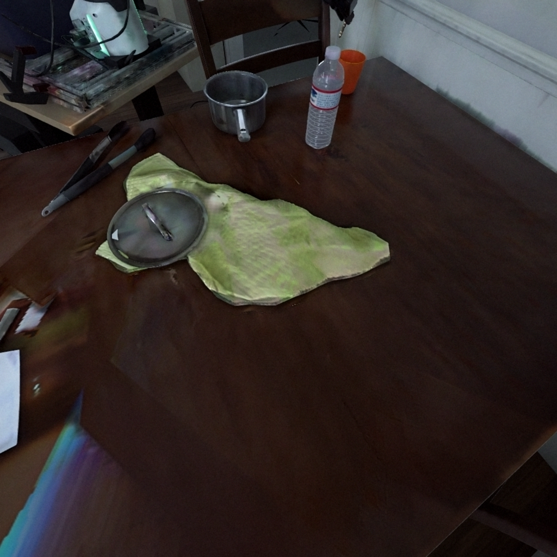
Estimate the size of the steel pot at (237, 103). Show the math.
Physical span ~ 16.5 cm
Edges: (231, 133), (237, 70)
Span in the image = sqrt((237 - 231)**2 + (133 - 70)**2) = 63 px
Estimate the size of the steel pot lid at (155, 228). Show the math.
Physical span ~ 19.5 cm
Edges: (111, 251), (204, 204)
Span in the image = sqrt((204 - 111)**2 + (251 - 204)**2) = 104 px
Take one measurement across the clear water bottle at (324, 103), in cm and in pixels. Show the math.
Physical span ~ 6.2 cm
Edges: (310, 101), (338, 105)
Span in the image = sqrt((338 - 310)**2 + (105 - 101)**2) = 28 px
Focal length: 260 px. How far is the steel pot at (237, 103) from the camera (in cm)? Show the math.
Distance = focal length * physical span / span in the image = 260 * 16.5 / 63 = 68.1 cm
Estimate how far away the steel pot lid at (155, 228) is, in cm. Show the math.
Distance = focal length * physical span / span in the image = 260 * 19.5 / 104 = 48.8 cm
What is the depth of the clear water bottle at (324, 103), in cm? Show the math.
Distance = focal length * physical span / span in the image = 260 * 6.2 / 28 = 57.6 cm
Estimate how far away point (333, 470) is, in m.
0.35
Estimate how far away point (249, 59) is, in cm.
76.9
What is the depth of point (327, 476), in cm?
34.6
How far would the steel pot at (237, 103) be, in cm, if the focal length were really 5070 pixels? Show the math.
Distance = focal length * physical span / span in the image = 5070 * 16.5 / 63 = 1327.9 cm
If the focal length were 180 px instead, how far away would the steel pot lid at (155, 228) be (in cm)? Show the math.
Distance = focal length * physical span / span in the image = 180 * 19.5 / 104 = 33.8 cm
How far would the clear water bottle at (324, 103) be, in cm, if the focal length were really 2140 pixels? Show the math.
Distance = focal length * physical span / span in the image = 2140 * 6.2 / 28 = 473.9 cm
